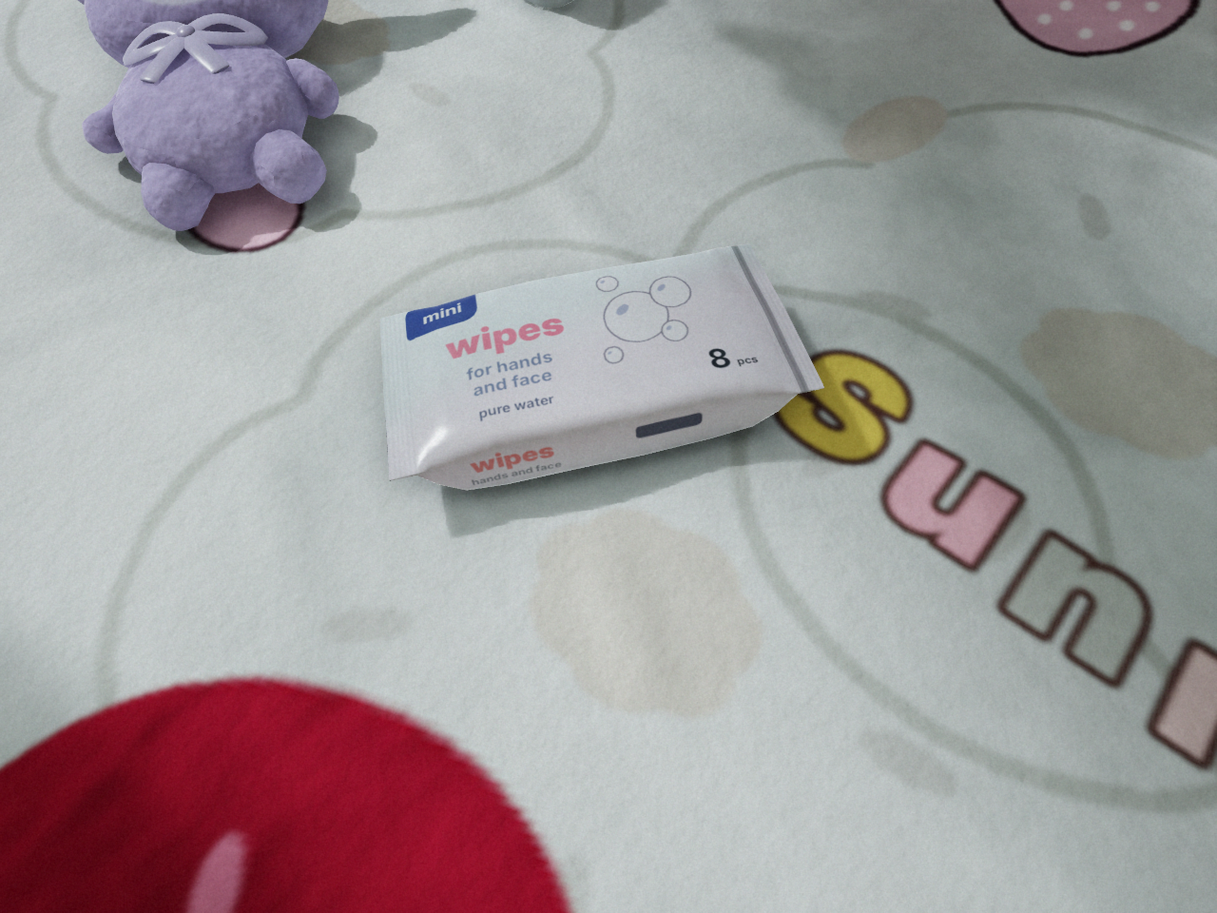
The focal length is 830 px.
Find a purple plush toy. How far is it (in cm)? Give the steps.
Pixel: (203, 117)
Endpoints: (89, 115), (329, 115)
Size in pixels = 329 - 89 = 240 px
Physical size ≈ 6.4 cm
Depth = focal length * physical size / size in pixels = 830 * 6.4 / 240 = 22.1 cm
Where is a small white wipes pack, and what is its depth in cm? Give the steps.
Pixel: (572, 345)
Endpoints: (385, 411), (792, 324)
Size in pixels = sqrt((792 - 385)^2 + (411 - 324)^2) = 416 px
Physical size ≈ 8.9 cm
Depth = focal length * physical size / size in pixels = 830 * 8.9 / 416 = 17.8 cm
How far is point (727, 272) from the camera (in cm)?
18.8
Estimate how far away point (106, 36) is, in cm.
24.3
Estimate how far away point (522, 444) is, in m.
0.166
